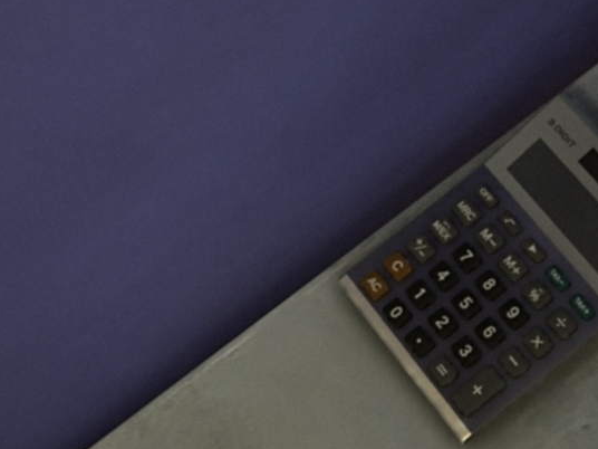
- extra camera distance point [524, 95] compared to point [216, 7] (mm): 225
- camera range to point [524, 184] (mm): 742
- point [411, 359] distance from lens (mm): 731
